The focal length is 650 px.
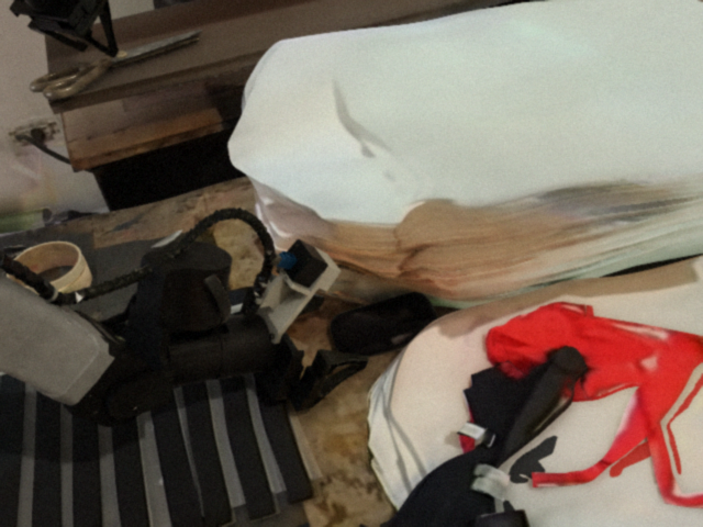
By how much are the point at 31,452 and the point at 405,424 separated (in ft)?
1.178

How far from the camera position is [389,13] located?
0.941m

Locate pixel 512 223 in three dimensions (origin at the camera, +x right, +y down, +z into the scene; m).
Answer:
(0.146, -0.036, 0.587)

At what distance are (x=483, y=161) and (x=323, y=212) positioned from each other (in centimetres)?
17.7

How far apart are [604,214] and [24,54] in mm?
1283

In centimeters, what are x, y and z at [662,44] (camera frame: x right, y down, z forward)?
(38.9, -27.4, 81.0)

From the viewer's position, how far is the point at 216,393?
2.177 feet

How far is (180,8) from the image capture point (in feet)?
3.423

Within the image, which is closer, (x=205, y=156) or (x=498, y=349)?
(x=498, y=349)

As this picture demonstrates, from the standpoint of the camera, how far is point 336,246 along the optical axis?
0.622 meters

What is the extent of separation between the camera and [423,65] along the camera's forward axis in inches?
31.22

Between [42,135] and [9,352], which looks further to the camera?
[42,135]

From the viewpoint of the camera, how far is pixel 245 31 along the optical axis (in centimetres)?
94.8

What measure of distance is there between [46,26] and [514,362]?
670 millimetres

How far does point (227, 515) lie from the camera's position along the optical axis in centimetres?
55.8

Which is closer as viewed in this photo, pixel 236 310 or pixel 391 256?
pixel 391 256

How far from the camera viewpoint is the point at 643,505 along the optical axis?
1.611 feet
